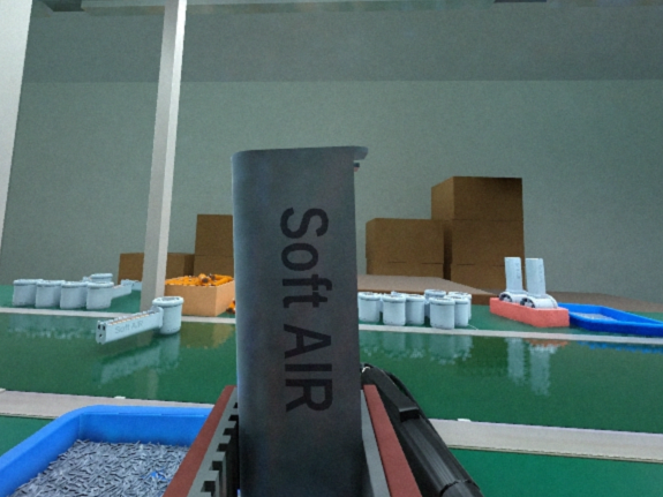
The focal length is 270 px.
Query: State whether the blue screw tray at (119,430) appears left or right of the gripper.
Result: The blue screw tray at (119,430)? left.
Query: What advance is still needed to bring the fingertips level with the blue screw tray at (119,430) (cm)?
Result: Around 15.0 cm to go.
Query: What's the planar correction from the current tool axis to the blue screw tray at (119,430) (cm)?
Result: Move the gripper 16.6 cm left and 13.7 cm down.
